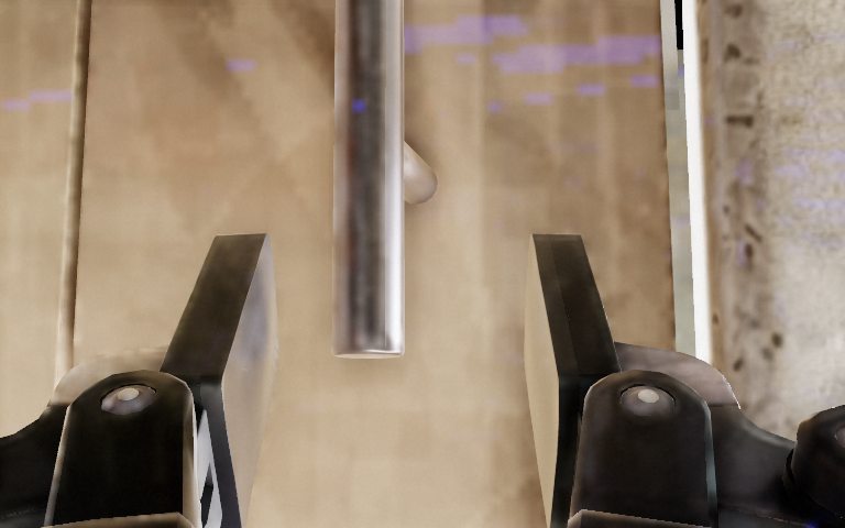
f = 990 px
The straight-line distance between the gripper tips and point x=22, y=50 is one hundred thirty-eight millimetres.
The straight-line distance between the gripper tips and point x=507, y=361 is fifty-five millimetres.
The straight-line distance between the gripper tips and point x=244, y=73 is ninety-three millimetres.
